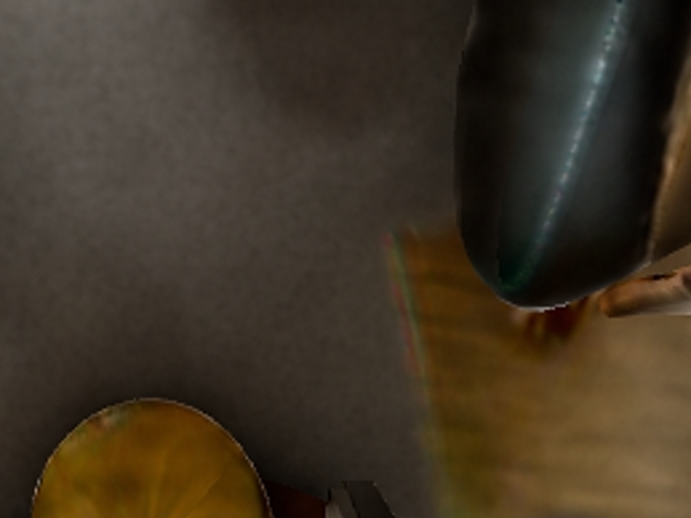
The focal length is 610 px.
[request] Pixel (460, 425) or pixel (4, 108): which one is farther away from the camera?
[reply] Pixel (460, 425) lies farther out.
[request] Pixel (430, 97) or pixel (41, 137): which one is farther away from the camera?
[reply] Pixel (430, 97) lies farther out.
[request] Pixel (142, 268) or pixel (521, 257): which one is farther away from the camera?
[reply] Pixel (142, 268) lies farther out.
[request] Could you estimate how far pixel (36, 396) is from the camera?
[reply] Approximately 14.0 centimetres.
